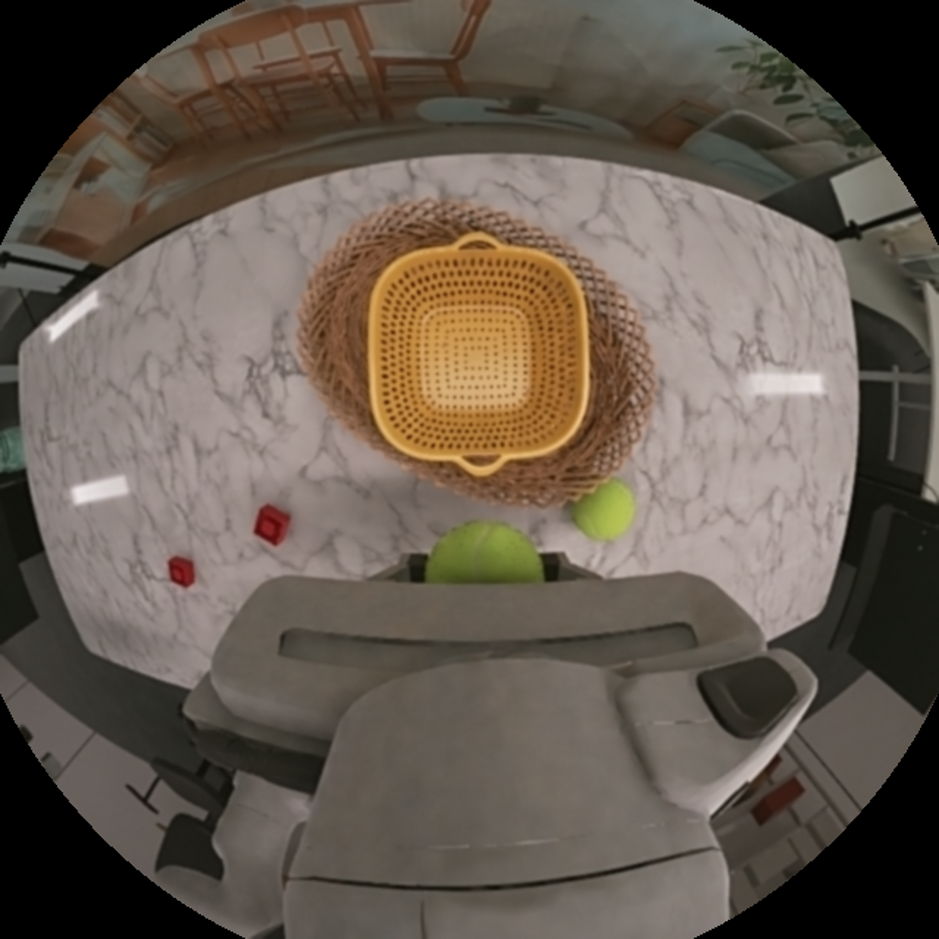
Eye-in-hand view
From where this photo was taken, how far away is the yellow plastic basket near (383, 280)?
23.2 centimeters.
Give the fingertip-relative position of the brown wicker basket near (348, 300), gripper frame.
Left by 11.9 centimeters, up by 18.1 centimeters, forward by 14.3 centimeters.
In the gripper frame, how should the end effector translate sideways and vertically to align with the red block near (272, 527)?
Left by 21.2 centimeters, down by 3.8 centimeters.
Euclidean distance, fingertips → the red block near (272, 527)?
25.1 centimeters.
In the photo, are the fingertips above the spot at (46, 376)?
No.
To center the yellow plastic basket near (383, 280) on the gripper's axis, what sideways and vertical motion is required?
Left by 7.0 centimeters, up by 17.7 centimeters.
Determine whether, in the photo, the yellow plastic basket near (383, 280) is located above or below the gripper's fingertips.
Above.
